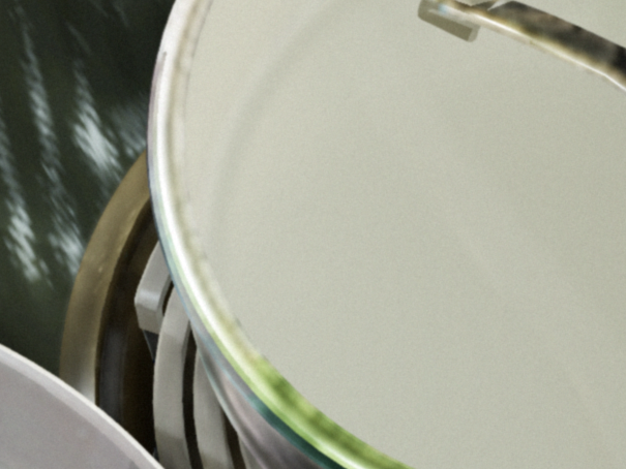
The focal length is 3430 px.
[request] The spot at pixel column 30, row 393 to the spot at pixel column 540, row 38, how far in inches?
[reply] The actual distance between the spot at pixel column 30, row 393 and the spot at pixel column 540, row 38 is close to 6.9 in.
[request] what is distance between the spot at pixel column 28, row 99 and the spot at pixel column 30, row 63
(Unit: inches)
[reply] The distance separating the spot at pixel column 28, row 99 and the spot at pixel column 30, row 63 is roughly 0.4 in.
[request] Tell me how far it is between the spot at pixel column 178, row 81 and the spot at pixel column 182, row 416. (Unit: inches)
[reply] The segment joining the spot at pixel column 178, row 81 and the spot at pixel column 182, row 416 has a length of 4.5 in.
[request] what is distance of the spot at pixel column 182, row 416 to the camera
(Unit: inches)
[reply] The z-distance from the camera to the spot at pixel column 182, row 416 is 37.0 in.
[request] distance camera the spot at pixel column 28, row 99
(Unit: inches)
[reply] The picture puts the spot at pixel column 28, row 99 at a depth of 38.7 in.
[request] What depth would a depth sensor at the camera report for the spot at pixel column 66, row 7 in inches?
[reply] Looking through the camera, the spot at pixel column 66, row 7 is about 39.1 in away.
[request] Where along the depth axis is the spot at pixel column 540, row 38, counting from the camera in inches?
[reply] The range from the camera to the spot at pixel column 540, row 38 is 32.3 in.
